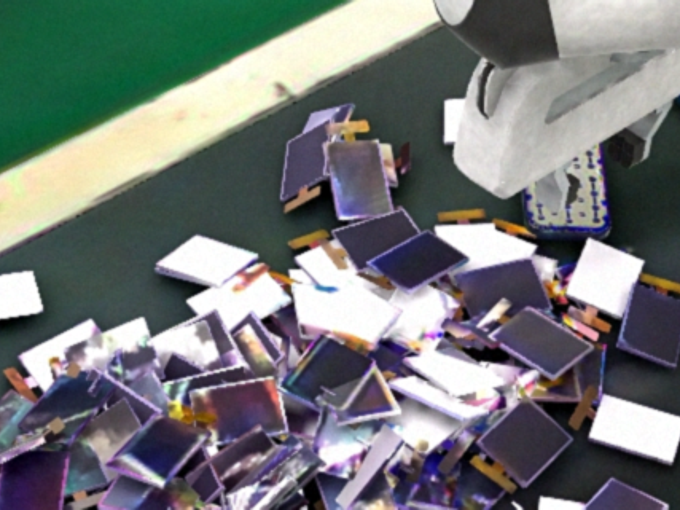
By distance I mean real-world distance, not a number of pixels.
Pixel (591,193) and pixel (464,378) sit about 0.2 meters from each other.
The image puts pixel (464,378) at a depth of 1.3 meters.
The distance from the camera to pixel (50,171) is 1.4 meters.
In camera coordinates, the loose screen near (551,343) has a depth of 1.3 meters.
